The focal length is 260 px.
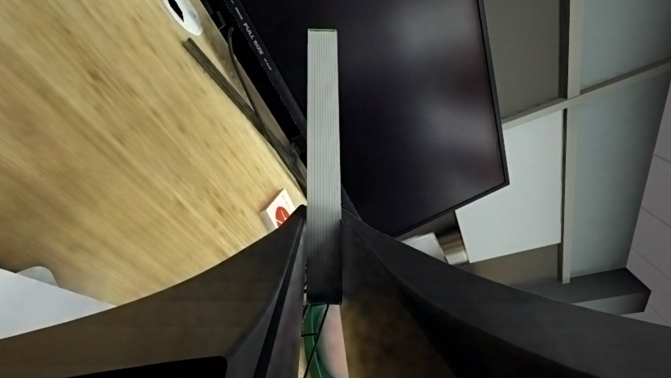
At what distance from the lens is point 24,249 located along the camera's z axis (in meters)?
0.141

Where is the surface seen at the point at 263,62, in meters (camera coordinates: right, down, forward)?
(-0.139, -0.244, 0.463)

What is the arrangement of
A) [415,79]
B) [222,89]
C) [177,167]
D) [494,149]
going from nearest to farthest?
[177,167] < [222,89] < [415,79] < [494,149]

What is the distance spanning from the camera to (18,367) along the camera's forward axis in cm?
1.1

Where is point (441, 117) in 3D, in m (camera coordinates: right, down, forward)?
(0.240, -0.169, 0.610)

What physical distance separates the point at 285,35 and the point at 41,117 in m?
0.389

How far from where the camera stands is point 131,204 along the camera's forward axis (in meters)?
0.213

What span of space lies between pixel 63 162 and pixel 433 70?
1.978ft

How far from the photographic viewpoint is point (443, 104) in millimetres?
595

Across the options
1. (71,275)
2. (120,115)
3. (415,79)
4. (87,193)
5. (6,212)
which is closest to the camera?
(6,212)

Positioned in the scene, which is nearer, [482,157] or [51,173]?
[51,173]

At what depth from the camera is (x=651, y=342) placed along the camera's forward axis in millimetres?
20

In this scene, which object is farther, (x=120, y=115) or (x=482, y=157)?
(x=482, y=157)

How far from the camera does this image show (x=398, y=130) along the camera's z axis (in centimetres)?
60.4

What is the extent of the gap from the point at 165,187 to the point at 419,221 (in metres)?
0.669

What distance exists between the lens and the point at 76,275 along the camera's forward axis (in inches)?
6.42

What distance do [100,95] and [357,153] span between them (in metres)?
0.482

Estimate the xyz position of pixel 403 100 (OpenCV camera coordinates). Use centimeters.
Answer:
(14.4, -19.6, 56.9)

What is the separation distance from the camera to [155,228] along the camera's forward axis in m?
0.228

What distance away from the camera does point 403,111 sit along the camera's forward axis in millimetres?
582

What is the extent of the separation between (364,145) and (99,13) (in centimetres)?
49.4

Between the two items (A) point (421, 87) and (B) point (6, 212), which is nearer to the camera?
(B) point (6, 212)

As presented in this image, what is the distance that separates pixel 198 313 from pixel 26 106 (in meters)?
0.263
